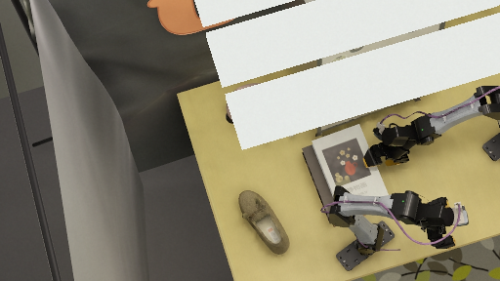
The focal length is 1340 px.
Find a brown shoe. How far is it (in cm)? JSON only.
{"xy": [251, 209], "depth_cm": 438.9}
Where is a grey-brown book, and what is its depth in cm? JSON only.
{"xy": [328, 197], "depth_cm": 437.2}
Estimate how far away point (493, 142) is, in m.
4.483
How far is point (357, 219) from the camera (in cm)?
409.9
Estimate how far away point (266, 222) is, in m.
4.410
